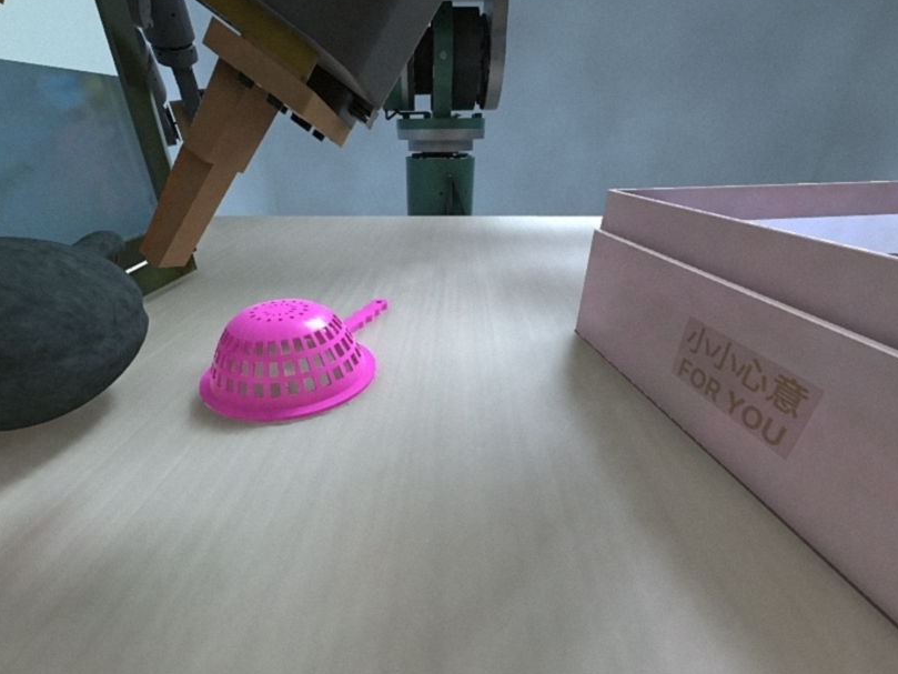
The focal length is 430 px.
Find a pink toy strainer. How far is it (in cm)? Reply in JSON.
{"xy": [253, 333], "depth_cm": 16.4}
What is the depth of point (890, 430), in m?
0.091
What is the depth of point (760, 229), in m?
0.119
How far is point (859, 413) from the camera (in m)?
0.097
